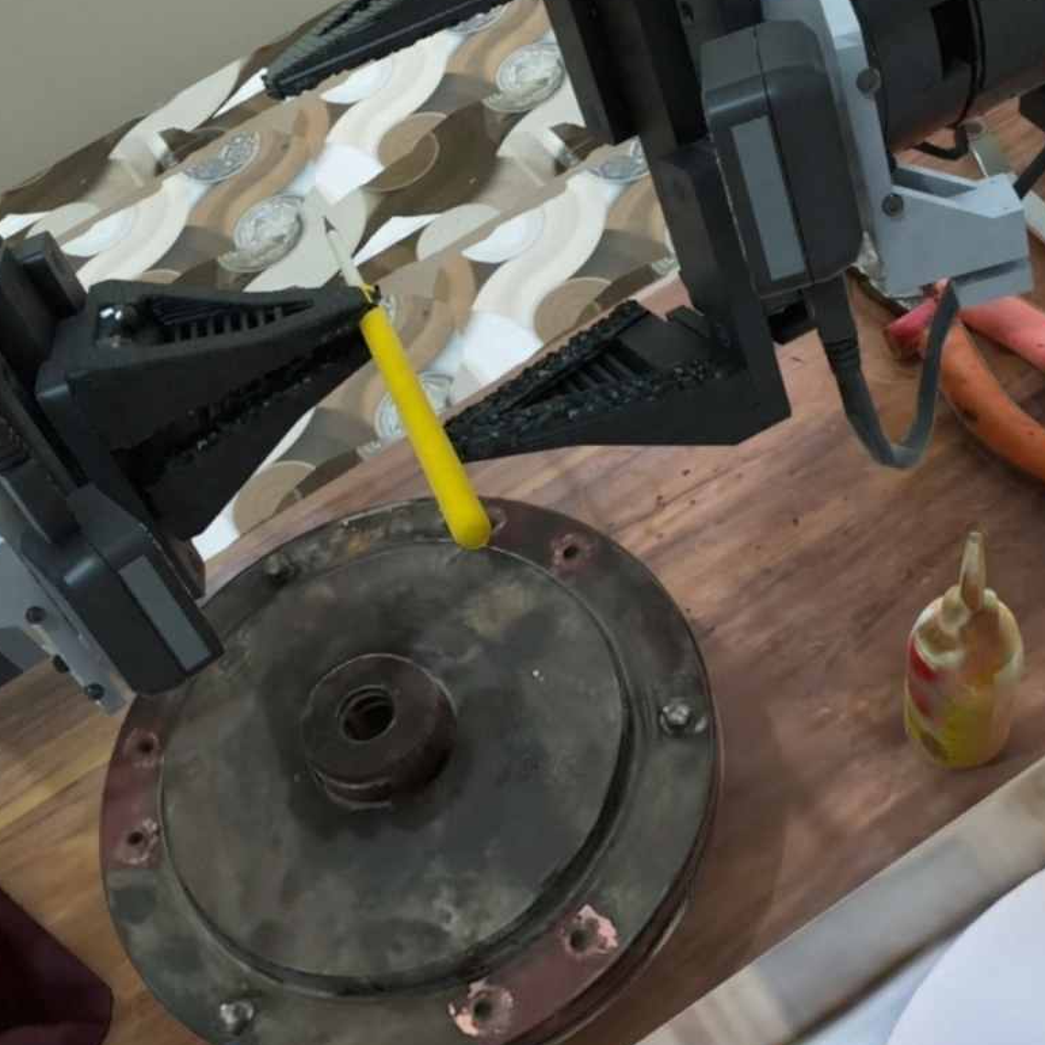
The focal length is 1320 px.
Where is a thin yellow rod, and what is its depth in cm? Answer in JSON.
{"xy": [435, 468], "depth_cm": 28.7}
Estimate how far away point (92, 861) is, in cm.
52.4
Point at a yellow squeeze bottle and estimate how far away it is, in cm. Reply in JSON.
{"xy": [942, 719], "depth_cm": 44.1}
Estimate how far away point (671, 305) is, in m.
0.61
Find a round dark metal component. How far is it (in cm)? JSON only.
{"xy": [460, 761], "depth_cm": 41.6}
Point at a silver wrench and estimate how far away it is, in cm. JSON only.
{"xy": [1041, 216], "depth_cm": 58.4}
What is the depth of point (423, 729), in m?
0.41
